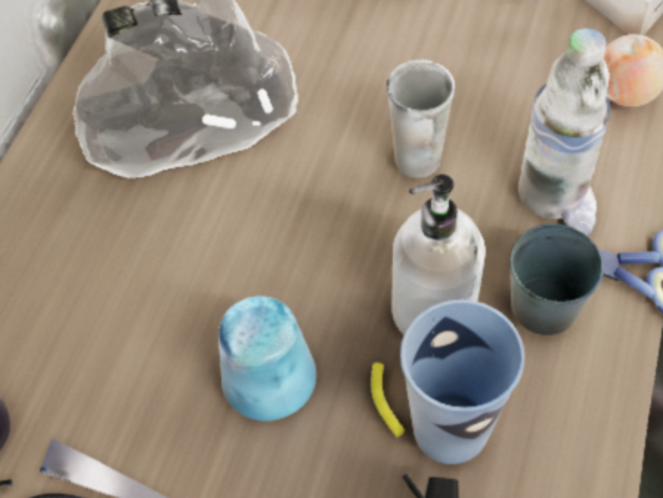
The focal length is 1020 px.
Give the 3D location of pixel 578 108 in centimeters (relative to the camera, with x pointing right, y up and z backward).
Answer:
(19.4, 11.1, -79.6)

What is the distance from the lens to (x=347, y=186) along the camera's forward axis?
3.103 ft

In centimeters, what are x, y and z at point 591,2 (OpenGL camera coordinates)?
(27.1, 25.7, -105.0)

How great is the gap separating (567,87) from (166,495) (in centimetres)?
44.3

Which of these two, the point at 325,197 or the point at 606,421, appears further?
the point at 325,197

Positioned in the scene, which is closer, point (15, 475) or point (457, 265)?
point (457, 265)

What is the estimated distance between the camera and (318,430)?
0.82 meters

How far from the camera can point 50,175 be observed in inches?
38.05

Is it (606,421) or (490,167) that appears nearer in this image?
(606,421)

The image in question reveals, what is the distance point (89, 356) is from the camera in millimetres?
867

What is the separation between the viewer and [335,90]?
3.301 feet

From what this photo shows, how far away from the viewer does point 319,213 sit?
3.057 ft

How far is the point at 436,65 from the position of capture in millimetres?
878

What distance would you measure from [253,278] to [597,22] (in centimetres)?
45.2

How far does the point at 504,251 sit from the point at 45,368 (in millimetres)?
402

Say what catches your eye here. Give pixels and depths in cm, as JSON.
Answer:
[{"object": "blue cup", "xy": [260, 345], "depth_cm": 76.8}, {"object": "dark cup", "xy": [555, 277], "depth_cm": 87.7}, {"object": "scissors", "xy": [660, 241], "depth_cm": 88.7}]

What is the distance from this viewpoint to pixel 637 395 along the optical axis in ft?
2.71

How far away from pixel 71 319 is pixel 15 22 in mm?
288
